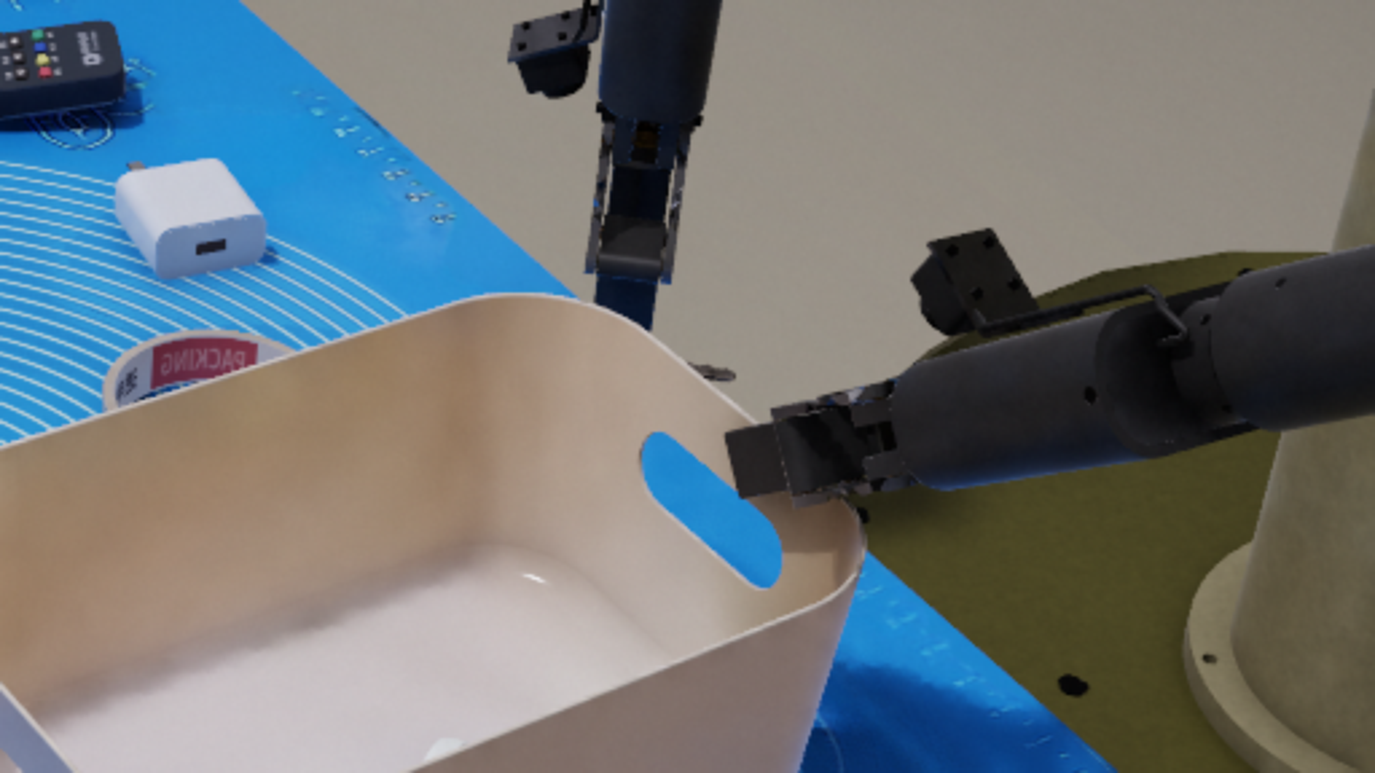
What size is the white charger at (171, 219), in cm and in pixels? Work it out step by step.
Real size ~ 6.1 cm
Opposite edges: (118, 221), (262, 216)
Apparent size = sqrt((262 - 118)**2 + (221 - 216)**2) = 144 px
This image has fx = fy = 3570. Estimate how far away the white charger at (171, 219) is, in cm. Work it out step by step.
Distance from the camera = focal length * real size / apparent size = 3570 * 6.1 / 144 = 151.2 cm
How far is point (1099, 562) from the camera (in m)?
1.496
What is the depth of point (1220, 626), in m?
1.450
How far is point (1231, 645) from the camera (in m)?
1.441
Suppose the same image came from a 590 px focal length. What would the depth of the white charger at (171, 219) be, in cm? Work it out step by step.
Distance from the camera = focal length * real size / apparent size = 590 * 6.1 / 144 = 25.0 cm
